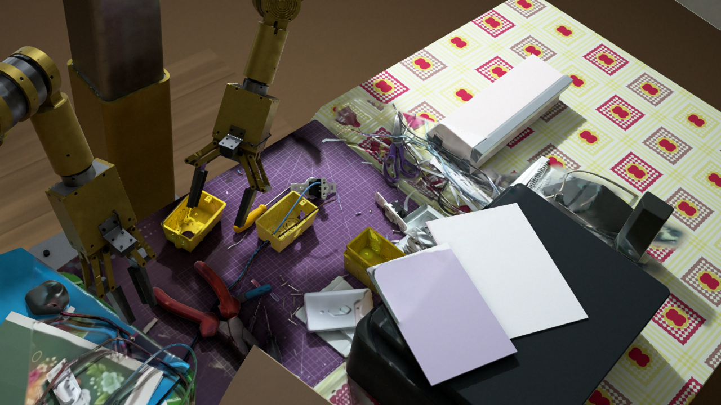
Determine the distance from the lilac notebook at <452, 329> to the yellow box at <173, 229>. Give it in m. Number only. 0.54
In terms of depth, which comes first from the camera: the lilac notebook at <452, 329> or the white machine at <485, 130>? lilac notebook
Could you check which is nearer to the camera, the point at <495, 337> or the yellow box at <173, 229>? point at <495, 337>
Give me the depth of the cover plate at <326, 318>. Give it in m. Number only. 1.41
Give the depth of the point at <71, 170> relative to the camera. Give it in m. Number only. 1.03
